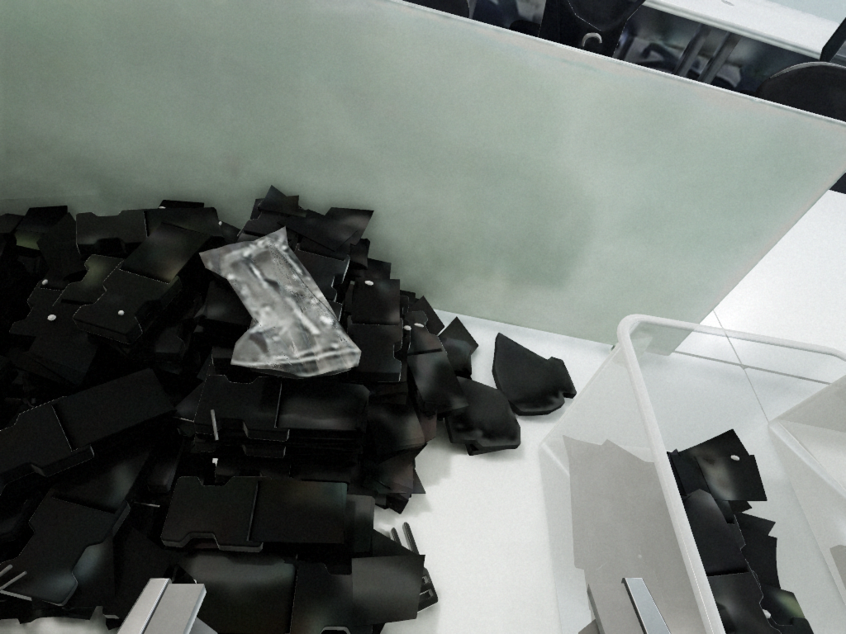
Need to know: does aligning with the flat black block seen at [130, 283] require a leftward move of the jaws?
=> Yes
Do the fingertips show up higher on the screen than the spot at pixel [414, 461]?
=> No.
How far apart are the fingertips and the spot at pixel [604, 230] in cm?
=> The distance from the fingertips to the spot at pixel [604, 230] is 42.1 centimeters.
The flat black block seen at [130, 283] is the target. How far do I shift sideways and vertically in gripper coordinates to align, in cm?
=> In the tool frame, pointing the fingers straight at the flat black block seen at [130, 283] calls for a shift of 20.4 centimeters left and 2.7 centimeters down.
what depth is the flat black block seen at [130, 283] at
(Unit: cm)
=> The flat black block seen at [130, 283] sits 36.4 centimeters from the camera.
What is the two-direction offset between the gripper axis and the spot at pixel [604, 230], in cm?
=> To center the spot at pixel [604, 230] on the tool axis, the gripper moves 17.8 centimeters right and 2.6 centimeters down.
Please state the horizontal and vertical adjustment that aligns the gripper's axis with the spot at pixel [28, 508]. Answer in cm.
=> The in-plane displacement from the gripper axis to the spot at pixel [28, 508] amounts to 22.8 centimeters left and 12.5 centimeters down.
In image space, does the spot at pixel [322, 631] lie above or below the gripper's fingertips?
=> In the frame, the spot at pixel [322, 631] is below the gripper's fingertips.
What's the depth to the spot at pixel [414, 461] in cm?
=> The camera depth at the spot at pixel [414, 461] is 41.8 centimeters.
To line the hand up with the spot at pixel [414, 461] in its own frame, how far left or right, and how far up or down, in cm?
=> Aligning the claw with the spot at pixel [414, 461] in the gripper frame takes 0.1 centimeters left and 18.0 centimeters down.
